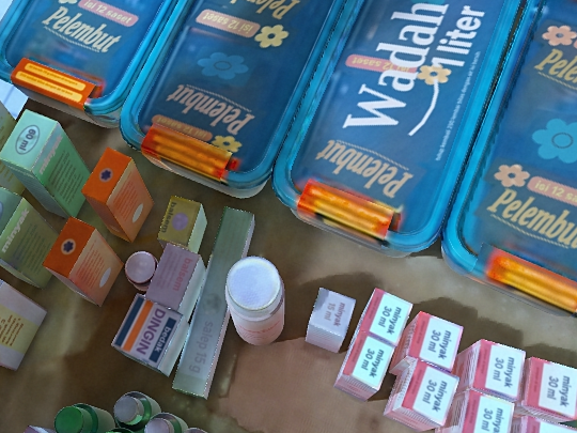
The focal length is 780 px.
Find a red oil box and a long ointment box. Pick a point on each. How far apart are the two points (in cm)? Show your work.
Red oil box: at (419, 344), depth ≈ 49.6 cm
Long ointment box: at (228, 247), depth ≈ 60.0 cm
Offset in the image plane ≈ 12.9 cm
Depth offset = 60.0 − 49.6 = 10.4 cm
Total distance = √(offset in the image plane² + depth offset²) = √(12.9² + 10.4²) = 16.6 cm
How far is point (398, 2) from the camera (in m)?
0.637
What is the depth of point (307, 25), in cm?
64.2
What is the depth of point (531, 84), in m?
0.605
